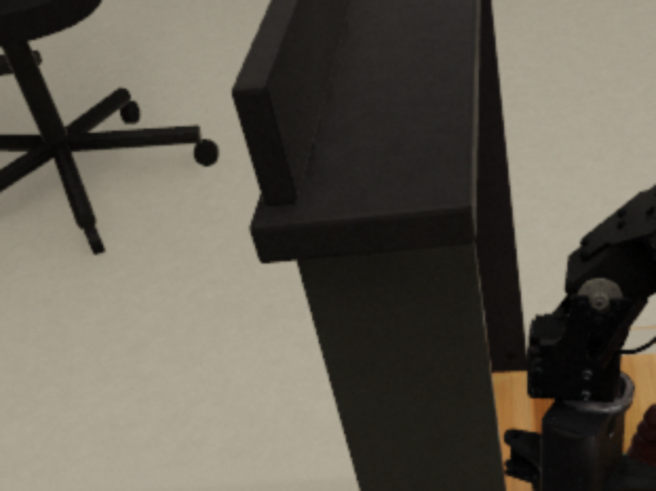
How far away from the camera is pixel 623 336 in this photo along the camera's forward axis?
424 millimetres

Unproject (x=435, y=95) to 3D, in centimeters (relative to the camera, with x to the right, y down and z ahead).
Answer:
(3.2, -4.3, 28.8)

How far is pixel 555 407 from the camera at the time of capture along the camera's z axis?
47.0cm

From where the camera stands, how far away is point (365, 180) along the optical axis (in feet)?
0.841

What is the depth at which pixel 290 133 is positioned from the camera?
25.3cm

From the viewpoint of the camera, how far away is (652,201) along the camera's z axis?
423mm

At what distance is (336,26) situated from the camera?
32.7cm

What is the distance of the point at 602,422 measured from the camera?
17.90 inches

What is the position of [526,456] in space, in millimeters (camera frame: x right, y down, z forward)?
(108, 114, 508)

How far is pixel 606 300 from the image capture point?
432mm

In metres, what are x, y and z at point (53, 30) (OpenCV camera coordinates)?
(-0.496, -0.385, 1.887)

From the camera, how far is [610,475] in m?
0.484
